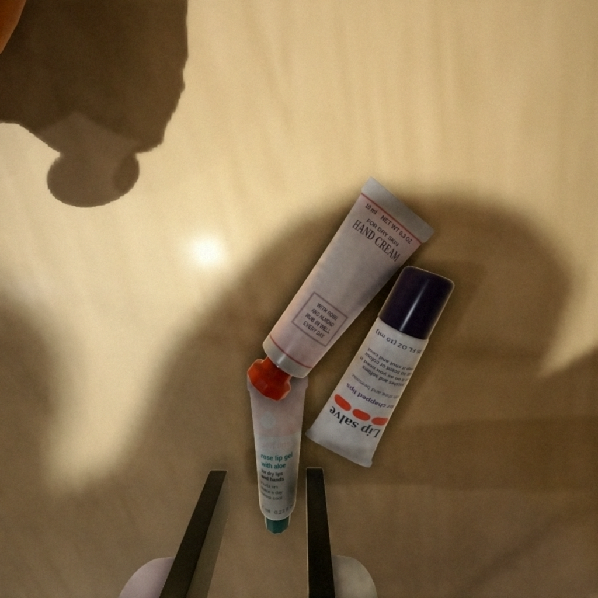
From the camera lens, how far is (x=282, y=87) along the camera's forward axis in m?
0.07

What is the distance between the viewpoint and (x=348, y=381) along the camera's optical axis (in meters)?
0.08

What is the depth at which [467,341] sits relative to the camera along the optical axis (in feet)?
0.29

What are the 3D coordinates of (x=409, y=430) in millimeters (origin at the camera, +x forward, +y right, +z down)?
(98, 49, 58)

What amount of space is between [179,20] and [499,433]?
19.7cm

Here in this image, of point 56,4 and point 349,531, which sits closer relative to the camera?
point 56,4

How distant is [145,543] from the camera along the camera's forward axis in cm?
11.5

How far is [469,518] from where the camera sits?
0.351 feet

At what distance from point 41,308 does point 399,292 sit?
140 mm

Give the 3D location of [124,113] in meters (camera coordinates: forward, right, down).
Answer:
(0.076, -0.060, -0.064)

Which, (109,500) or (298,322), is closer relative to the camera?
(298,322)

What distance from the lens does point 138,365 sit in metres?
0.10

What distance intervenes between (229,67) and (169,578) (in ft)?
0.51

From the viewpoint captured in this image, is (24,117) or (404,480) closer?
(24,117)

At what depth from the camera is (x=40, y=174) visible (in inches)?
3.17

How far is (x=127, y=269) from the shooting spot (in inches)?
3.41

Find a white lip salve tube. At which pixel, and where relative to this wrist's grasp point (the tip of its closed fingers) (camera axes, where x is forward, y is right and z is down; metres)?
(381, 376), offset (-0.021, 0.042, -0.054)

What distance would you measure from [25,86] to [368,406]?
0.16m
